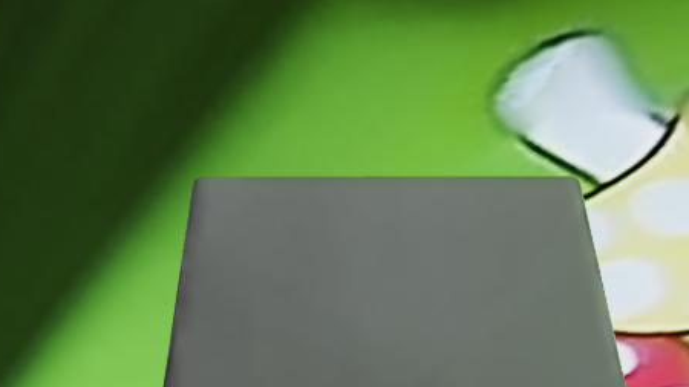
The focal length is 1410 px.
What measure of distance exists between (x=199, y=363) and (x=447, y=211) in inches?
1.10

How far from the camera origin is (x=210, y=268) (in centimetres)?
11.7

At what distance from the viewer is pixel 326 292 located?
11.5cm

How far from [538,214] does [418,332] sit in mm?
19

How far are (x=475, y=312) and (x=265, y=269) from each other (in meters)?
0.018

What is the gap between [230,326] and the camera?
0.111 m

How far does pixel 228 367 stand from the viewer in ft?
0.353

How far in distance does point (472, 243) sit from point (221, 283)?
2.2cm

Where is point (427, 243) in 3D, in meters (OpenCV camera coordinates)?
(0.007, 0.004, 0.120)

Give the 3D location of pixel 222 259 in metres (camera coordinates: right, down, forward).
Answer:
(-0.010, 0.006, 0.118)

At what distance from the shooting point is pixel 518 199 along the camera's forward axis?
12.5 cm

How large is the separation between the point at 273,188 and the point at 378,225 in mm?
11

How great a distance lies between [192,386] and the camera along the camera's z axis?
106mm

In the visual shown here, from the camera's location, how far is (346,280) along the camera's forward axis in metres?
0.116

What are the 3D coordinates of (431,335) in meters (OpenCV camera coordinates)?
(0.007, 0.011, 0.110)

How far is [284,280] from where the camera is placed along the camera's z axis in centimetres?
11.6

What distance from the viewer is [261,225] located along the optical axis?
12.2 centimetres
